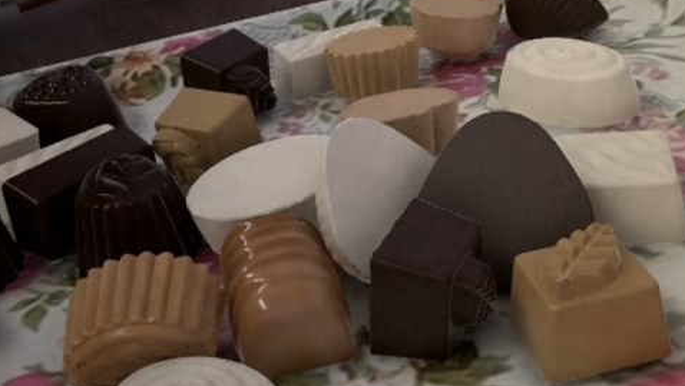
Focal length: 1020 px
Measured point to point, the brown ribbed chocolate at (291,314) and the dark chocolate at (410,314) are 2 cm apart.
A string stretched from the light brown chocolate at (456,35) to the spot at (281,15) would measure 7 cm.
The light brown chocolate at (456,35) and the dark chocolate at (410,314) differ in depth, and the closer of them is the dark chocolate.
Of the brown ribbed chocolate at (291,314) and the spot at (225,171), the lower depth value goes to the brown ribbed chocolate at (291,314).
